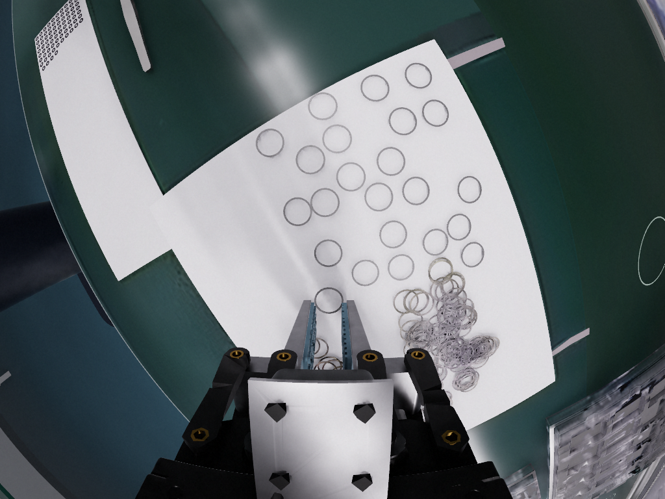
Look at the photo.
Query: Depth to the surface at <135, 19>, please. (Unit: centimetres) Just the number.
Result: 14.7
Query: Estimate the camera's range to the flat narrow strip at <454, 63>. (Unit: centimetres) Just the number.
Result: 16.4
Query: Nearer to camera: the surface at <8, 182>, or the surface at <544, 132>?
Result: surface at <544, 132>
